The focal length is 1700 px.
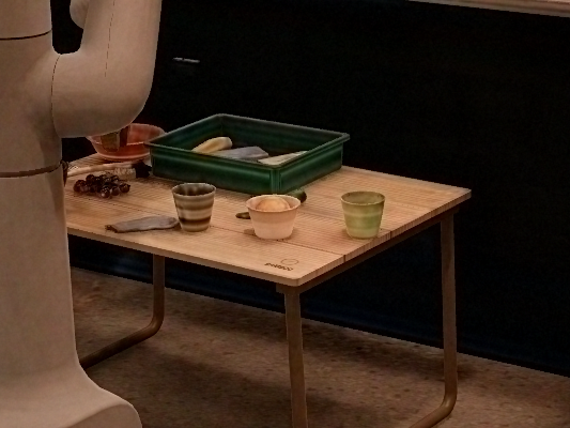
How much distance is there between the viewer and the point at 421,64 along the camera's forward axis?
138.11 inches

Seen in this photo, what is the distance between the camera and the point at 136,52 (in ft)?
8.712

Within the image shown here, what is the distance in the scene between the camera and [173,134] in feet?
11.171

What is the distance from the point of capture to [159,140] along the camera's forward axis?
3.370 meters

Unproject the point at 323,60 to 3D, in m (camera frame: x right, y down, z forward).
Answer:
(0.082, -0.327, 3.637)

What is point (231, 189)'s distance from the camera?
3.254m

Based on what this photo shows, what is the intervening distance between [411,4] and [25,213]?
1.131 metres

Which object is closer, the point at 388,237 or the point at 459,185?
the point at 388,237

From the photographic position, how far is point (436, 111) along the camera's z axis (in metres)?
3.519

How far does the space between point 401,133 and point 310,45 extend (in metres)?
0.277

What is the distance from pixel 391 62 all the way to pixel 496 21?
0.262 metres

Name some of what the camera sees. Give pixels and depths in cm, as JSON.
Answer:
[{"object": "striped container", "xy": [191, 211], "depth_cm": 300.9}, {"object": "grey cloth", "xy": [168, 220], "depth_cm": 307.4}, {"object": "green cup", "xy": [357, 213], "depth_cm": 295.6}, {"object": "dark grapes", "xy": [104, 186], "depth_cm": 324.5}]

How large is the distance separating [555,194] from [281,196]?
66.8cm

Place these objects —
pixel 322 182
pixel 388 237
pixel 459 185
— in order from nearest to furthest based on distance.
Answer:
pixel 388 237, pixel 322 182, pixel 459 185

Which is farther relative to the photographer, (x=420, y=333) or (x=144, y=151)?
(x=420, y=333)

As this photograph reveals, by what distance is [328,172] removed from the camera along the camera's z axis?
334.4 centimetres

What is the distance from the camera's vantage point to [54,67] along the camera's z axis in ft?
8.642

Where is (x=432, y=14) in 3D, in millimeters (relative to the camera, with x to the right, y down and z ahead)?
(300, -405, 3463)
